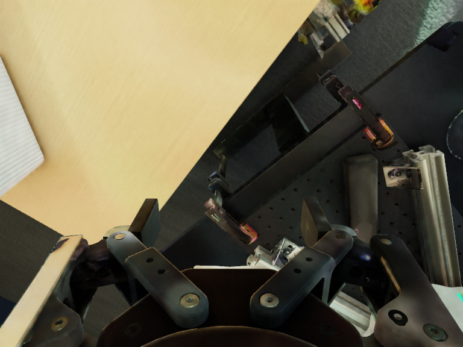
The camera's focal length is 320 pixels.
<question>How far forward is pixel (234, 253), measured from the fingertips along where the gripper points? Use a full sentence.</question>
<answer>Moving straight along its axis, the tool tip reaches the level of pixel (234, 253) after 0.293 m.</answer>
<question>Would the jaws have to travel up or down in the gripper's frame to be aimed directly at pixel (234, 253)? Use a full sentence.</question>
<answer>To aim directly at pixel (234, 253), the end effector must shift, in its own frame, down.</answer>
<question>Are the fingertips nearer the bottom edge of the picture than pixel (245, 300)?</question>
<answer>No.</answer>
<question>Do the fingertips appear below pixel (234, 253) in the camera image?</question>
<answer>No.</answer>
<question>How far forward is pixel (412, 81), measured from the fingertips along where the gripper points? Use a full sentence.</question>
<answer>Moving straight along its axis, the tool tip reaches the level of pixel (412, 81) after 0.272 m.</answer>
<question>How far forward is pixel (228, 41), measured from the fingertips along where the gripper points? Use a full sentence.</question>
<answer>Moving straight along its axis, the tool tip reaches the level of pixel (228, 41) after 0.316 m.</answer>
